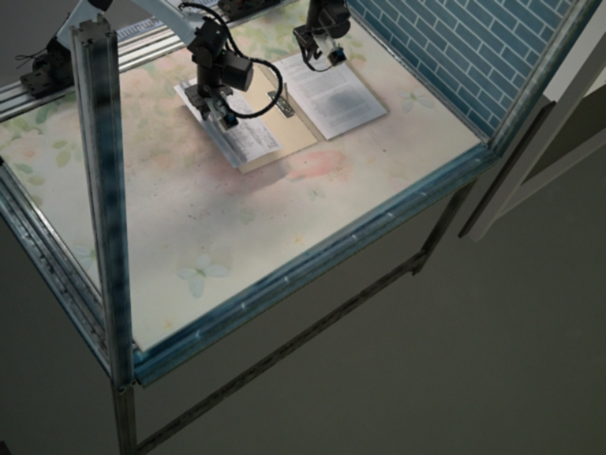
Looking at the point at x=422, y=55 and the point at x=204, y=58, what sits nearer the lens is the point at x=204, y=58.
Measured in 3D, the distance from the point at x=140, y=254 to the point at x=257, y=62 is 1.7 ft.
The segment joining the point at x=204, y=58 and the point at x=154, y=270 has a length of 1.6 ft.
